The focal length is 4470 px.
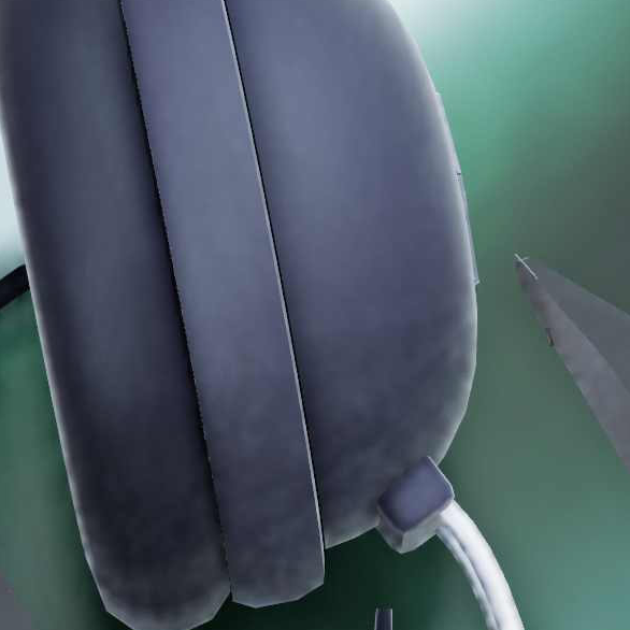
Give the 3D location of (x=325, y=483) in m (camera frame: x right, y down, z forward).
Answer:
(0.001, 0.023, 0.604)

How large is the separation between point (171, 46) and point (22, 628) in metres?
0.081

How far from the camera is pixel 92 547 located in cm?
60.1

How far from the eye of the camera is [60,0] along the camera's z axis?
591 mm

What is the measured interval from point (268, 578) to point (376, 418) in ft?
0.094

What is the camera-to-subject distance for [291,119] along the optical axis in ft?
1.937

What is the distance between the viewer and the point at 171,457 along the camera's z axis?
58.7 centimetres

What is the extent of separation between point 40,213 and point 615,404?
7.9 centimetres

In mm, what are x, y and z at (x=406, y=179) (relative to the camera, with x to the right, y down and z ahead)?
(12, -18, 598)

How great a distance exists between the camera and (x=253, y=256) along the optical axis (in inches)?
22.89

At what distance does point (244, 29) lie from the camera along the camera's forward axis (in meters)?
0.596

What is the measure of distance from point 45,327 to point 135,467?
0.072 feet

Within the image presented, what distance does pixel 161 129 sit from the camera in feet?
1.913

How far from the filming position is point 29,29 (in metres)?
0.590

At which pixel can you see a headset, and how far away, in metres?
[157,203], 0.583 metres
